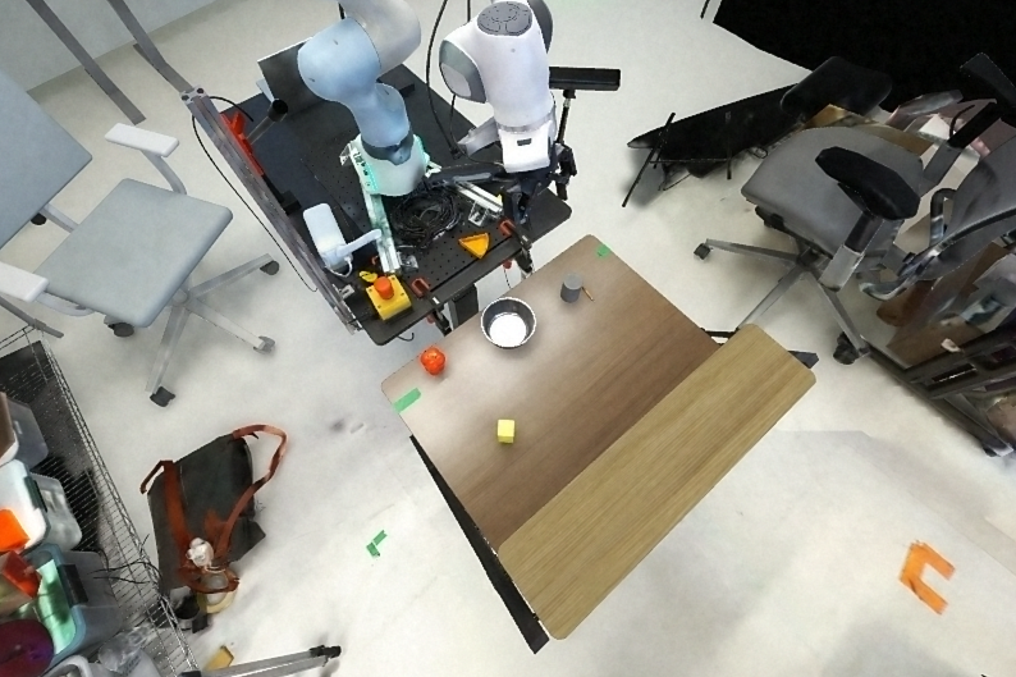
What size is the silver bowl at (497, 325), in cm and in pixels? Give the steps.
Physical size ≈ 11.7 cm
Opposite edges: (490, 340), (527, 303)
Size in pixels = √((527 - 490)² + (340 - 303)²) = 52 px
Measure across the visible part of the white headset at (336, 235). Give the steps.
Physical size ≈ 15.7 cm
Opposite edges: (306, 210), (356, 252)
Size in pixels = √((356 - 306)² + (252 - 210)²) = 65 px
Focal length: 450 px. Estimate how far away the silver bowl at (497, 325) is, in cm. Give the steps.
Depth = focal length · physical size / size in pixels = 450 · 11.7 / 52 = 101.2 cm
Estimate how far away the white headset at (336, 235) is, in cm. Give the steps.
Depth = focal length · physical size / size in pixels = 450 · 15.7 / 65 = 108.7 cm
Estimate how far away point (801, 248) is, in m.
1.70
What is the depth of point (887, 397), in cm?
160.1
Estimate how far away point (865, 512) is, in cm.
143.3
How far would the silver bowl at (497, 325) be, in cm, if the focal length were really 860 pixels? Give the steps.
Depth = focal length · physical size / size in pixels = 860 · 11.7 / 52 = 193.5 cm
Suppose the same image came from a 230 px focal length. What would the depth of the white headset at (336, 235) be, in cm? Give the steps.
Depth = focal length · physical size / size in pixels = 230 · 15.7 / 65 = 55.6 cm
